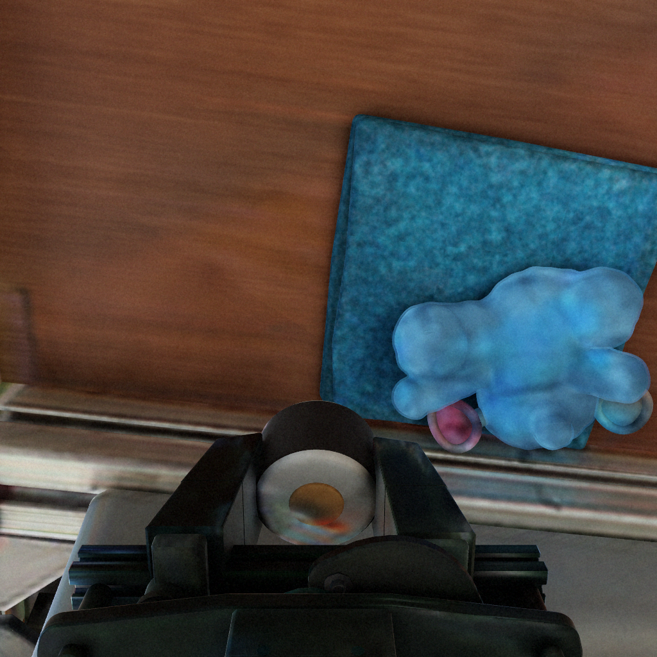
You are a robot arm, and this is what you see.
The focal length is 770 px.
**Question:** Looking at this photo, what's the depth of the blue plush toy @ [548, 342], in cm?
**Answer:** 23.1 cm

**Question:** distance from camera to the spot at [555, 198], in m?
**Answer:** 0.235 m

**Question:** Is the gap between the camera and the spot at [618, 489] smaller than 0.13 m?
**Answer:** No

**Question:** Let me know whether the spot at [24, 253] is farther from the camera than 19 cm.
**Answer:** Yes

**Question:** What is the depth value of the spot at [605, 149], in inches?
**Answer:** 9.3 in

